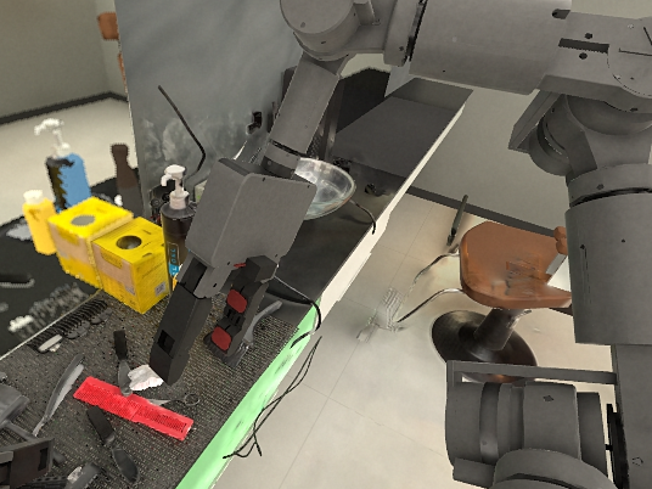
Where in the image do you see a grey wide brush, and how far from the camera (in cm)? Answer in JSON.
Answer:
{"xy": [0, 409], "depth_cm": 49.9}

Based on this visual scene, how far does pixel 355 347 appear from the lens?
2110mm

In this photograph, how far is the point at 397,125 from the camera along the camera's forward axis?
202.1 cm

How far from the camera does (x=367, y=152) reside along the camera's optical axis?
1.666 m

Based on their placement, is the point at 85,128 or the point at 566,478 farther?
the point at 85,128

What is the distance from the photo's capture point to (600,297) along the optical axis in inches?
13.81

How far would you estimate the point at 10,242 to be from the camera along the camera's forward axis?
54.8 cm

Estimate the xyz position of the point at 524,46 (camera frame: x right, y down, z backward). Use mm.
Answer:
(149, -153, -343)

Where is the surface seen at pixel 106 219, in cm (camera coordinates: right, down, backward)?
(-44.8, -4.6, -71.6)

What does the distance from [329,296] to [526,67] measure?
2.469 feet

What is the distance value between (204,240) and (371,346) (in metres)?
1.861

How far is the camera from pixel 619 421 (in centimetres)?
33.6

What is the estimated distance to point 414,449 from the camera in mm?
1693

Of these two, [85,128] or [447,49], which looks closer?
[447,49]

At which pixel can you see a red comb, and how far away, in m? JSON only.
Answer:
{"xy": [119, 406], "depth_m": 0.561}

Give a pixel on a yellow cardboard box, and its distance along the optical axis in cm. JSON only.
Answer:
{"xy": [138, 282], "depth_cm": 68.9}

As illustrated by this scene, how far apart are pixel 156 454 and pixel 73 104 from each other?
563mm

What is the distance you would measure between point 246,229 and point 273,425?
4.825ft

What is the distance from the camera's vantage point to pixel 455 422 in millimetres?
367

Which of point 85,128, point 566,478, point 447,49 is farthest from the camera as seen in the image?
point 85,128
